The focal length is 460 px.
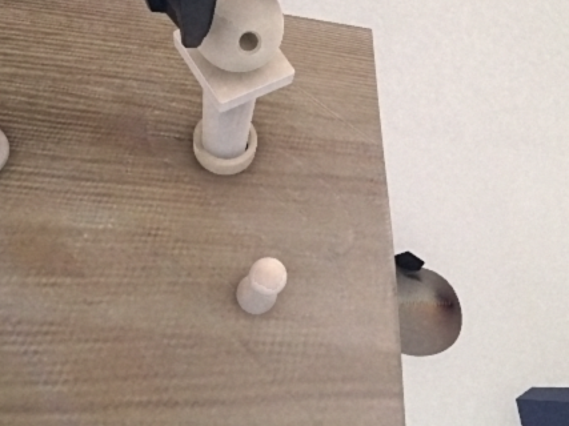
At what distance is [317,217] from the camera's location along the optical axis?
1.040 feet

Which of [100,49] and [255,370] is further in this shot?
[100,49]

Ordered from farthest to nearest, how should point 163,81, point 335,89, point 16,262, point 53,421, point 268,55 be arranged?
point 335,89 > point 163,81 > point 16,262 > point 53,421 > point 268,55

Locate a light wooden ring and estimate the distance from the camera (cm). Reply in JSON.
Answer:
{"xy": [231, 168], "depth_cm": 30.7}

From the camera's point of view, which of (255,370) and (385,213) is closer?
(255,370)

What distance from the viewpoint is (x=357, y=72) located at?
1.194 feet

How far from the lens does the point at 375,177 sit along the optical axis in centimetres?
33.5

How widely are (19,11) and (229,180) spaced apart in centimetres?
18.9

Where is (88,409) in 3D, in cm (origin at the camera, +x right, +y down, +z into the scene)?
(-10.3, 10.4, 25.9)

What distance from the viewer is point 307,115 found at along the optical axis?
343 millimetres

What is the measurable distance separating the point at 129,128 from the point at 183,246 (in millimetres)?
90

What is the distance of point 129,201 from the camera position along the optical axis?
300mm

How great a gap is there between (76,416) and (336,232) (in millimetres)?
182

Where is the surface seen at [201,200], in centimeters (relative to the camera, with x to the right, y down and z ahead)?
(-5.3, -0.9, 30.8)

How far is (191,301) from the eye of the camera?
11.25 inches

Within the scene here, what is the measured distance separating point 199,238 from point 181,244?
0.011 meters

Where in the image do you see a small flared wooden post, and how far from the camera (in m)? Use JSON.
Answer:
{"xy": [264, 290], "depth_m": 0.237}

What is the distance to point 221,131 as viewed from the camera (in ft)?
0.897

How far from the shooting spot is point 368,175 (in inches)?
13.17
